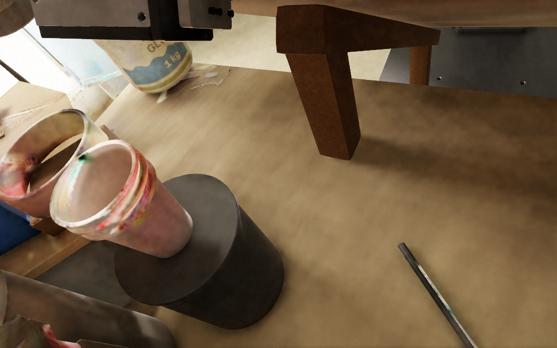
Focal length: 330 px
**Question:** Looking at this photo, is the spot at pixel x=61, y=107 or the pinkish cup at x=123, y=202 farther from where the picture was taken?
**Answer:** spot at pixel x=61, y=107

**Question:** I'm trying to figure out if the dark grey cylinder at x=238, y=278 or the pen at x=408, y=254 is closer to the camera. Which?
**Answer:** dark grey cylinder

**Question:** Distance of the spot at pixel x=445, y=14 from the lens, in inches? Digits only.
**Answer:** 14.2

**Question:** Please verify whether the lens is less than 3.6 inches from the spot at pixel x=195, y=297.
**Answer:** No.

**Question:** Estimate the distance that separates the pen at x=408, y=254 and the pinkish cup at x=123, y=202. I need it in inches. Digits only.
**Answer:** 8.0

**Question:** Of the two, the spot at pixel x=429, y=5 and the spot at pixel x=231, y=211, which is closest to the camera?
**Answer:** spot at pixel x=231, y=211

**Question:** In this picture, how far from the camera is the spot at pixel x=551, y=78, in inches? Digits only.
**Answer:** 30.7

